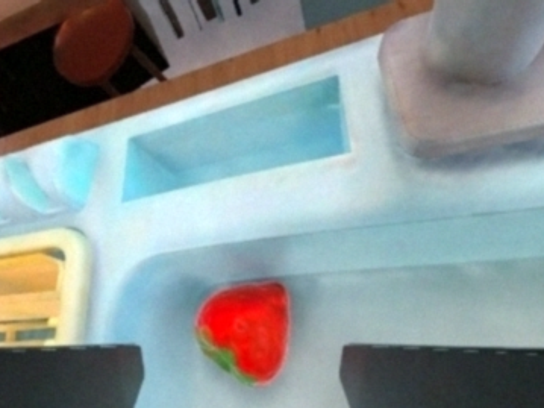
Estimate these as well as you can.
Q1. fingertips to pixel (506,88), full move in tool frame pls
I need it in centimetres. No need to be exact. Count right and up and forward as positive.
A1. (7, 7, 2)

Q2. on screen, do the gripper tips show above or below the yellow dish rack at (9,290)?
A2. Below

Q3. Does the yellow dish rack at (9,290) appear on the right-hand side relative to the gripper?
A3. No

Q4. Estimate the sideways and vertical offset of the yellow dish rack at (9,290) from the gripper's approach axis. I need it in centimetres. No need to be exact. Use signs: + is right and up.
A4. (-11, -2)

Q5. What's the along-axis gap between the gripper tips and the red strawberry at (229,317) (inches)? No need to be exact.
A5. 1

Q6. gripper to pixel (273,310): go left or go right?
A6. right

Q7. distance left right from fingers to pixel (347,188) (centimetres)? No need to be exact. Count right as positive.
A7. 3

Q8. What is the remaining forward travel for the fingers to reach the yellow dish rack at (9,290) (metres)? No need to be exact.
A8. 0.06

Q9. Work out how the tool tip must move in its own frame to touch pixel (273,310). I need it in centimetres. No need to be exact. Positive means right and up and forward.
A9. (1, -1, 4)

